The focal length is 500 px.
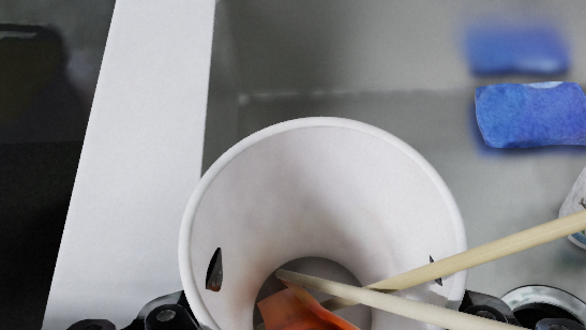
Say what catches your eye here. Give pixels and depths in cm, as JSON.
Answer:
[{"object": "blue sponge", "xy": [527, 104], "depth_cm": 51.9}]

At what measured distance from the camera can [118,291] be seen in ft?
0.979

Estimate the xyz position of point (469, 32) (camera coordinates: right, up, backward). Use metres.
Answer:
(0.174, 0.130, -0.481)

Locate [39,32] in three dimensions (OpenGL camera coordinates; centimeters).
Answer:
(-79.0, 41.5, -159.2)

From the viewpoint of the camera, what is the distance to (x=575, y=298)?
448 millimetres

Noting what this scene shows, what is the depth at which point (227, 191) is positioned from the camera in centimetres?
17.9

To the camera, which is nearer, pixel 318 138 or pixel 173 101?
pixel 318 138

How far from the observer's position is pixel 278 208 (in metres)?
0.214

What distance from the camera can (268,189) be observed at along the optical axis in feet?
0.655

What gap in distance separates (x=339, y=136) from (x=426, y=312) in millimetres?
72

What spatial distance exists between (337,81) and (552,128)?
8.97 inches

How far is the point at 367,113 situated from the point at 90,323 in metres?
0.442

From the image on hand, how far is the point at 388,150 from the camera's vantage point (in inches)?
6.92

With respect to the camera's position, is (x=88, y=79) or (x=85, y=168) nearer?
(x=85, y=168)

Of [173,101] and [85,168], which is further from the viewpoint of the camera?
[173,101]

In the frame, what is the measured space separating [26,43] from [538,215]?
1.577m

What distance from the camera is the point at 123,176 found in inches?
13.20

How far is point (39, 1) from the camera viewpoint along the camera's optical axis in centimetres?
165.9
